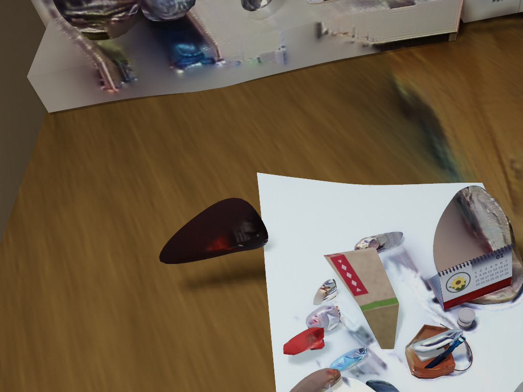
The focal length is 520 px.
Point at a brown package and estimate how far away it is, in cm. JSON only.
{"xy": [378, 307], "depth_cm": 169.1}
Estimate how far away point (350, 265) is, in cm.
170.1
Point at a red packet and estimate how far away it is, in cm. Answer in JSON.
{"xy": [312, 343], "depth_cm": 162.1}
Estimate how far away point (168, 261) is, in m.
2.03
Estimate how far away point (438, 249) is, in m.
1.87
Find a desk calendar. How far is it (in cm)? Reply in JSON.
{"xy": [481, 275], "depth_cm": 168.0}
